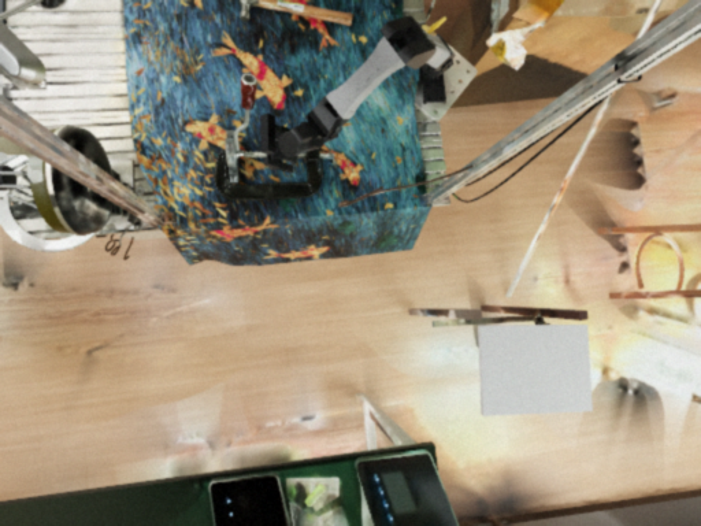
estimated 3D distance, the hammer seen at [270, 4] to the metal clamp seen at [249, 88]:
0.41 metres
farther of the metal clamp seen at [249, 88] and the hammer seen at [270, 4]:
the hammer
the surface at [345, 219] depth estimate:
1.25 metres
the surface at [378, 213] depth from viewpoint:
1.25 metres
